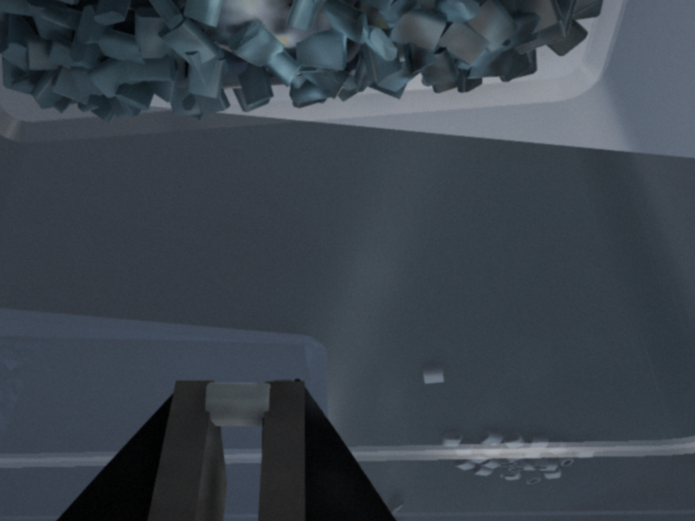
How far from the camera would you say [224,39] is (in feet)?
0.48

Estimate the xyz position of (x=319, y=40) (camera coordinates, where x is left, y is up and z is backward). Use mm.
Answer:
(6, 49, -146)

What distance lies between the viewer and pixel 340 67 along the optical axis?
5.85 inches

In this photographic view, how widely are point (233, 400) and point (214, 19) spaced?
8.3cm

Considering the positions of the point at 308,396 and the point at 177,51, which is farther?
the point at 177,51

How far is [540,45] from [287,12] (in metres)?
0.07

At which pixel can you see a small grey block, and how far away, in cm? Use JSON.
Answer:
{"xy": [220, 395], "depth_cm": 9.4}

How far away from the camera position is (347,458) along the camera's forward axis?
0.291ft

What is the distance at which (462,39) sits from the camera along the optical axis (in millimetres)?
153

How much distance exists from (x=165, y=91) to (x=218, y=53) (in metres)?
0.02

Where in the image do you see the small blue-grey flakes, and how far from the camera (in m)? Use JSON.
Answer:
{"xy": [284, 7], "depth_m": 0.139}

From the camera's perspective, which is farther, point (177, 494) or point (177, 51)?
point (177, 51)

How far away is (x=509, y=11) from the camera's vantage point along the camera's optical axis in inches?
6.13

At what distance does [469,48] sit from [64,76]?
0.10 metres

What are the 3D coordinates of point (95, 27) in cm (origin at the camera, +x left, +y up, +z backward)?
(5.6, 5.2, -14.3)

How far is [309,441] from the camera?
0.298 ft

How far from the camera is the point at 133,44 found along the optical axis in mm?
146

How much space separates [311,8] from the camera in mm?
136
